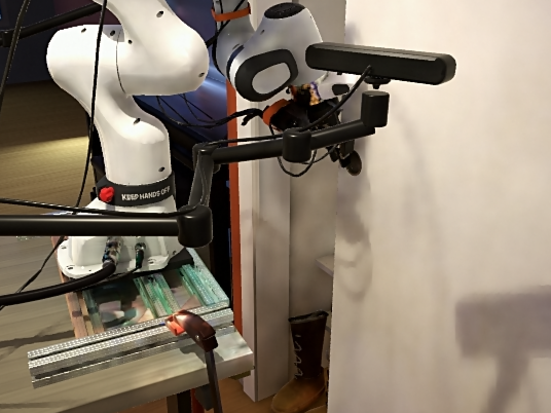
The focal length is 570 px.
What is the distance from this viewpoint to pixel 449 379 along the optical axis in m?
1.06

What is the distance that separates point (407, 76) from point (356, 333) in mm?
796

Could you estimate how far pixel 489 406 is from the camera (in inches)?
38.88

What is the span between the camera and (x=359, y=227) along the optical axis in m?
1.19

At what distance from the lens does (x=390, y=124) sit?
1044 mm

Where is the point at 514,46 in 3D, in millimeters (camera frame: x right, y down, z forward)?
(332, -222, 794)

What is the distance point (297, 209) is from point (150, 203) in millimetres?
757

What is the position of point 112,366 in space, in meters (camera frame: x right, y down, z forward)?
(-0.231, 0.226, 0.813)

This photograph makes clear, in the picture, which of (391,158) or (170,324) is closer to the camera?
(170,324)

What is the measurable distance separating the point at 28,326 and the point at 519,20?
2.803 feet

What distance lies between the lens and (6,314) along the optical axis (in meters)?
0.93

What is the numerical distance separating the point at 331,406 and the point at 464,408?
47.9 cm

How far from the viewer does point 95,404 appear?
756 millimetres

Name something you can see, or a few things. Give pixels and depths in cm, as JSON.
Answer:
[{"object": "boot", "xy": [300, 399], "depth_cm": 177.8}]

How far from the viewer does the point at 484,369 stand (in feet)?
3.21

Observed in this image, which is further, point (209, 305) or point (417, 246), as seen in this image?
point (417, 246)

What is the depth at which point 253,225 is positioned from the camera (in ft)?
5.16

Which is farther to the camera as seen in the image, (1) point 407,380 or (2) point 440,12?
(1) point 407,380
